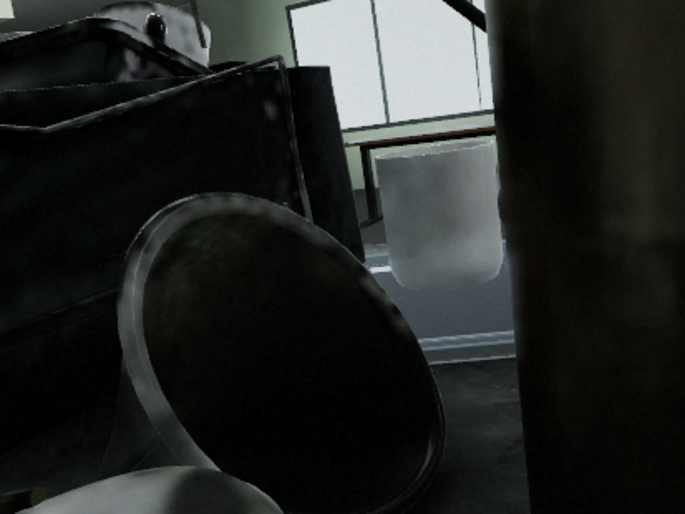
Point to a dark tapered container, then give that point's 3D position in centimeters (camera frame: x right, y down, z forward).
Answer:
(332, 377), at (-0.4, 4.6, 26.8)

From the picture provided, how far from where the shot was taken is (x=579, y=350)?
0.118 meters

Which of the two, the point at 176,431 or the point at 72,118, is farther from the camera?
the point at 72,118

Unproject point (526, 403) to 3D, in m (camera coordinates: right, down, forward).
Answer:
(0.036, 0.029, 0.142)

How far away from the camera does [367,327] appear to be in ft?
0.872

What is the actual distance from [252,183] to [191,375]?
0.676ft

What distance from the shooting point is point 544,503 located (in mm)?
140

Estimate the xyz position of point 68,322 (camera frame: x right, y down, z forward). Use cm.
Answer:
(-12.5, 3.0, 31.7)

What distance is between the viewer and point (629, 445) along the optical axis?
11.3 cm

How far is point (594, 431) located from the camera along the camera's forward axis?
0.390 feet

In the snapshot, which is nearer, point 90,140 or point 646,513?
point 646,513

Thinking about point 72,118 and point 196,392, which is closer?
point 196,392

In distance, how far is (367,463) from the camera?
0.802 feet

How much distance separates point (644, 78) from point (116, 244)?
0.286m

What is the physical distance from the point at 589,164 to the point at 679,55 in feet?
0.065

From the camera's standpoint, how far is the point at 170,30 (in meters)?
0.431

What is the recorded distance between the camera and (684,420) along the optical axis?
105mm

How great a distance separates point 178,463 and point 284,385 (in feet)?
0.273
